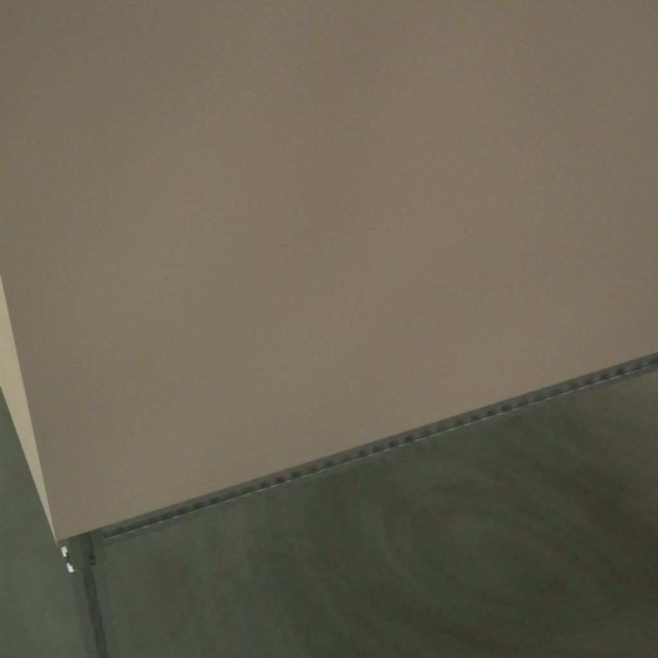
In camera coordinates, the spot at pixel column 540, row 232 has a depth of 1126 millimetres.
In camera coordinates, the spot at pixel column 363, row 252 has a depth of 1058 millimetres.
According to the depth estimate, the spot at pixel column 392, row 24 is 936 millimetres from the camera.
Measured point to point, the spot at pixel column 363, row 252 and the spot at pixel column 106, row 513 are 310 millimetres apart.
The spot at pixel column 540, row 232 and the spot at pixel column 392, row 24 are 267 millimetres apart.
